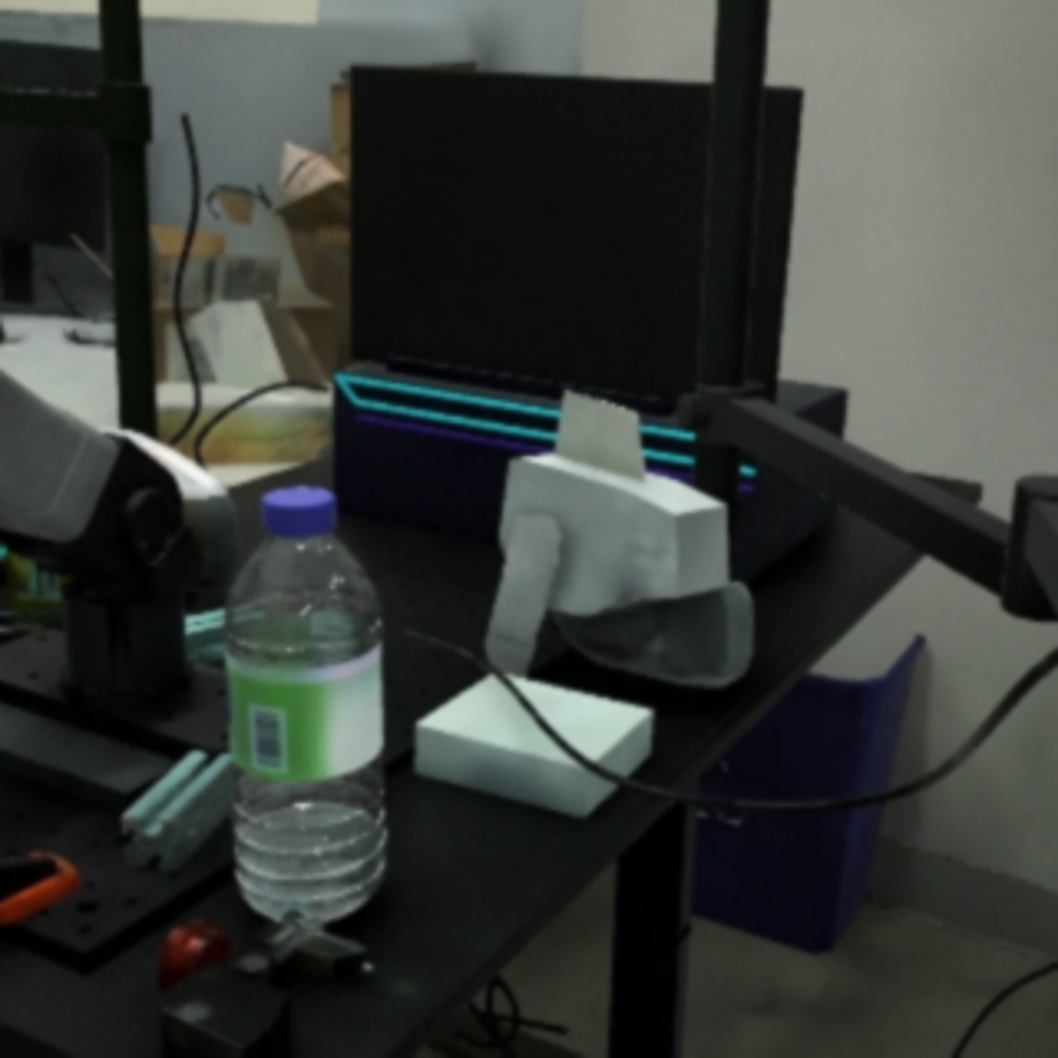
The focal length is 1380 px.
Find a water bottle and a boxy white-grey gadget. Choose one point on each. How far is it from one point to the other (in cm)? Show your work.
Water bottle: at (289, 828), depth ≈ 59.1 cm
Boxy white-grey gadget: at (662, 600), depth ≈ 84.8 cm
Offset across the image ≈ 18.4 cm
Depth offset = 84.8 - 59.1 = 25.7 cm
Straight-line distance = √(offset across the image² + depth offset²) = √(18.4² + 25.7²) = 31.6 cm
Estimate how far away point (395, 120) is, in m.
1.120
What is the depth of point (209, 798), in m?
0.665
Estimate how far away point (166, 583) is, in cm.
71.6
